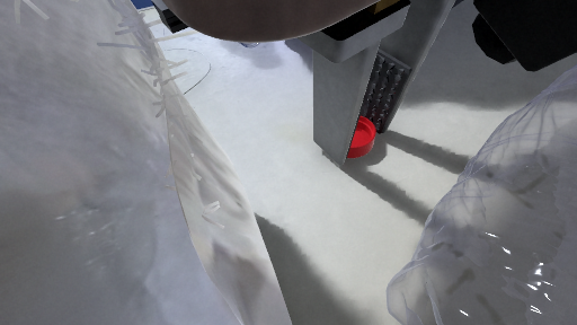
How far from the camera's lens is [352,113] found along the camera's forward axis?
0.099m

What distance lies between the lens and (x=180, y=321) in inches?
3.97

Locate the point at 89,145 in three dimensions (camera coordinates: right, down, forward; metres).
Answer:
(-0.103, -0.009, 0.117)

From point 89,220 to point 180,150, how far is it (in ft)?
0.377

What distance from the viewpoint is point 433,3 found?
0.288 ft

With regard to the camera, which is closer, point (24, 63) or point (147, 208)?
point (24, 63)

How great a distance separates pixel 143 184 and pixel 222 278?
3.86 inches

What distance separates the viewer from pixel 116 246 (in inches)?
5.11

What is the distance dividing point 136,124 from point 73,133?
0.030 metres

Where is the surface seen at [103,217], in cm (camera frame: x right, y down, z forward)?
(-11.1, 3.3, 13.5)

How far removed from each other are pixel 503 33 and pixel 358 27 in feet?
0.112

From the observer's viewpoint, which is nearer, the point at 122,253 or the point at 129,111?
the point at 129,111

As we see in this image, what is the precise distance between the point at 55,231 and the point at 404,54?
21.2 cm

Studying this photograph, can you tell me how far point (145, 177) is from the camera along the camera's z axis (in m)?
0.136

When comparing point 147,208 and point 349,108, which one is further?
point 147,208

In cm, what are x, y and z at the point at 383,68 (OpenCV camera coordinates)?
(5.0, -5.0, 12.0)

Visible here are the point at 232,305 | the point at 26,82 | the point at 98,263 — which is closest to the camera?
the point at 232,305

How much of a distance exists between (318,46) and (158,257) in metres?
0.129

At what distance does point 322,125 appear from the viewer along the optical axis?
0.417 ft

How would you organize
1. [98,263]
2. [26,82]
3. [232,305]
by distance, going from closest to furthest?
1. [232,305]
2. [26,82]
3. [98,263]

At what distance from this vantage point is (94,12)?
0.065 metres

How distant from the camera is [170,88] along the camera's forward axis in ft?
0.222

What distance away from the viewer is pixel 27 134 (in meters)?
0.105
